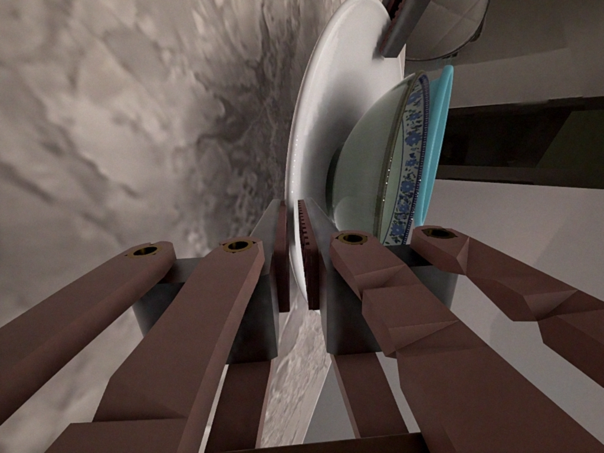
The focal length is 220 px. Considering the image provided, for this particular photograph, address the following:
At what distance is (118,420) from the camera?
17 mm

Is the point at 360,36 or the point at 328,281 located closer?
the point at 328,281

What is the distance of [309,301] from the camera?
0.199ft

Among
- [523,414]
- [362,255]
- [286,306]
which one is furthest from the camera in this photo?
[286,306]

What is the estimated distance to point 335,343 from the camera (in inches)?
1.91

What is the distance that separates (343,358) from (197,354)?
39 millimetres

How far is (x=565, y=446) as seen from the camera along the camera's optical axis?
0.014 m

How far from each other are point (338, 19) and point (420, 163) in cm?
16.2

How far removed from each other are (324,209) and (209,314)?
15.3 cm

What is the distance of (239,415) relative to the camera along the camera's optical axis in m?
0.040

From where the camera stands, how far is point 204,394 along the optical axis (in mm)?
19

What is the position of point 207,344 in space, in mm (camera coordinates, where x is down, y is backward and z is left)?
(12, -22, 10)

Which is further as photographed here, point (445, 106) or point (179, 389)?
point (445, 106)

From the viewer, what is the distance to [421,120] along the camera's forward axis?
19.1 cm

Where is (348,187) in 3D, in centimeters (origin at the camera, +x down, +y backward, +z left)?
(-2.3, -12.7, -2.7)

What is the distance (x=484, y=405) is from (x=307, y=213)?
0.071 meters

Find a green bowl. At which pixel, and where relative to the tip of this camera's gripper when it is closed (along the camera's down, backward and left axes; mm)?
(395, 125), offset (-45, 4, -49)

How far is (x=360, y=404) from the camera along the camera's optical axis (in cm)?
4.1
